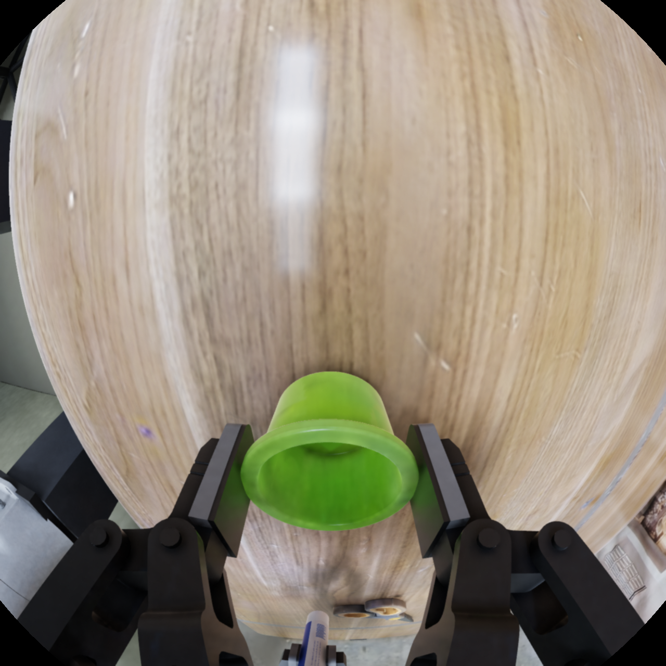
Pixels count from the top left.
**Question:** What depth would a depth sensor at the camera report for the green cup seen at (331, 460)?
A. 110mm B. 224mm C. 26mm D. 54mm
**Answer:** A. 110mm

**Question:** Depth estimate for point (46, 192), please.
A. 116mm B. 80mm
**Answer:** B. 80mm

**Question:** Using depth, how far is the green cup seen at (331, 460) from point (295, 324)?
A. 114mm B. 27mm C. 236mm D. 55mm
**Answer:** D. 55mm

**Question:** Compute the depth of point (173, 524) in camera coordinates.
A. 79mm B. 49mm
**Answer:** B. 49mm

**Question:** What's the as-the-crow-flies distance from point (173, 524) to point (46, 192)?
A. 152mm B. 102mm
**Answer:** A. 152mm

